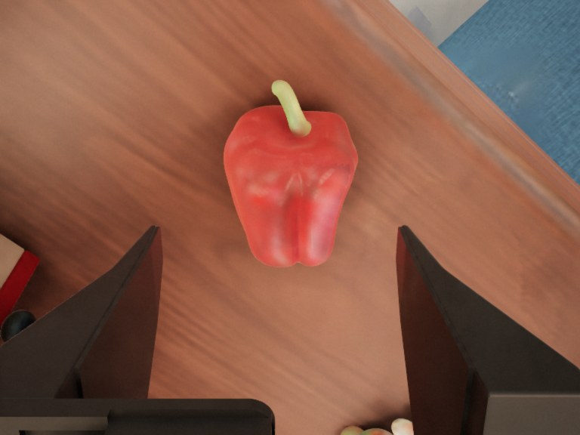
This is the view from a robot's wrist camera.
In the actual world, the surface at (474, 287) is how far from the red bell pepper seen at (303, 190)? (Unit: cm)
Just about 12.4 centimeters.
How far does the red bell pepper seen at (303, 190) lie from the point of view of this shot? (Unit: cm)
Its depth is about 23.5 centimeters.
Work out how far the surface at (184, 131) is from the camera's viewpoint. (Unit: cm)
27.4 centimeters or so.
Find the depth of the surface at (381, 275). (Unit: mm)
The surface at (381, 275) sits about 312 millimeters away.
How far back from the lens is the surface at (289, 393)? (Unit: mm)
I'd say 350 millimeters.
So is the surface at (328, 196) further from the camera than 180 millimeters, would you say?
yes
